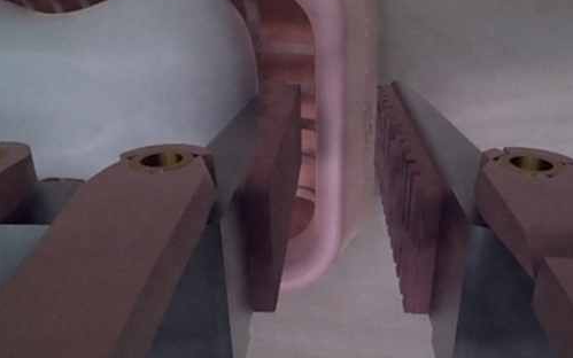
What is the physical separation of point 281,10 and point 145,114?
5.4 cm

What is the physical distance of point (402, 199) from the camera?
65 millimetres

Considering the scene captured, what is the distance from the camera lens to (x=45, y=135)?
0.11 m

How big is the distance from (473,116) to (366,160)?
3.1cm

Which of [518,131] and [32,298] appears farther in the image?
[518,131]

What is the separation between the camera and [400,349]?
15.1 cm

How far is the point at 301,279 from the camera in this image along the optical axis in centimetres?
11.7

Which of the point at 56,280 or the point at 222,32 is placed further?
the point at 222,32

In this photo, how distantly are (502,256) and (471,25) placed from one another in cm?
9.1

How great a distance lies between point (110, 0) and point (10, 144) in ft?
0.20

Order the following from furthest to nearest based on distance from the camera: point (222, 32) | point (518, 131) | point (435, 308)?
point (518, 131), point (222, 32), point (435, 308)

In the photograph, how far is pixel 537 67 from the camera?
11.4 centimetres

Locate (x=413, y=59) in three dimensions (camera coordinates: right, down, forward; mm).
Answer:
(34, -32, 124)

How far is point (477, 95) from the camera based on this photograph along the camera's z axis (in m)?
0.12

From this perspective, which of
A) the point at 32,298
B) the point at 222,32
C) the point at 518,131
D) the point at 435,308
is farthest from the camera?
the point at 518,131

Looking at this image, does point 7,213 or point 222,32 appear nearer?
point 7,213

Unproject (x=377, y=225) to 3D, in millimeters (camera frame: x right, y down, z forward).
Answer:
(28, 14, 141)

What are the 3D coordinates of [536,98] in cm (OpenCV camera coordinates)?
(6.4, -2.1, 11.6)

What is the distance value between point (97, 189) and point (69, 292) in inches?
0.57

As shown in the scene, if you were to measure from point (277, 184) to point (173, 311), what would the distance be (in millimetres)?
22

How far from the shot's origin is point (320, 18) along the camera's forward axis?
98 millimetres

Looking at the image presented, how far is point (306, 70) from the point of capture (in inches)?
5.23

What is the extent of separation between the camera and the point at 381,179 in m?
0.09
